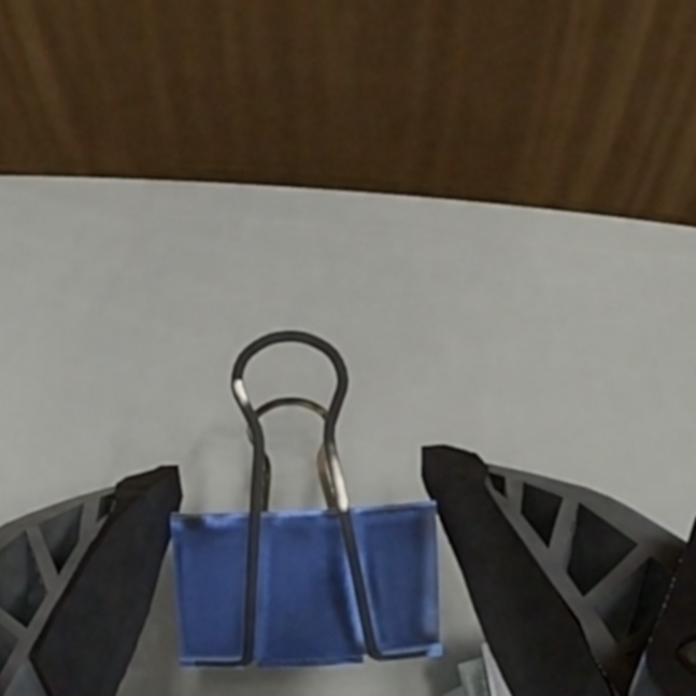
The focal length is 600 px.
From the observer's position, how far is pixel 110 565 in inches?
3.13

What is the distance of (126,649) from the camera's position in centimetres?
8.2

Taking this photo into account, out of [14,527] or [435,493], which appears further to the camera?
[435,493]

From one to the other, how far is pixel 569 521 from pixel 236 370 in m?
0.065

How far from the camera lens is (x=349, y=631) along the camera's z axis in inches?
4.32

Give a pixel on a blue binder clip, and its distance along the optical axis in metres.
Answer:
[240,567], 0.110 metres

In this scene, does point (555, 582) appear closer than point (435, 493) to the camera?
Yes

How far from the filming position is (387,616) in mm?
111

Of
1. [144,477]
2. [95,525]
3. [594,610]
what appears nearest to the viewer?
[594,610]

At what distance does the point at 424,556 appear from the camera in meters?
0.112

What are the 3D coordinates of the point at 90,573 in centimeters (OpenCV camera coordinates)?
(-3.4, 3.2, 7.2)

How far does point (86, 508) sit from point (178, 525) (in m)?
0.023

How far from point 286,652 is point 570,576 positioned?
0.057m

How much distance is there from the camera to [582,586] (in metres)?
0.083

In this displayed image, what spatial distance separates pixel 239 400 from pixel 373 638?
54 millimetres

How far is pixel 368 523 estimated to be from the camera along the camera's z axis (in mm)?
112

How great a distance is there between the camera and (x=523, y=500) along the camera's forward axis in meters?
0.096

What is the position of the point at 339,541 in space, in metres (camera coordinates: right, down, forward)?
(-0.001, 0.038, 0.112)
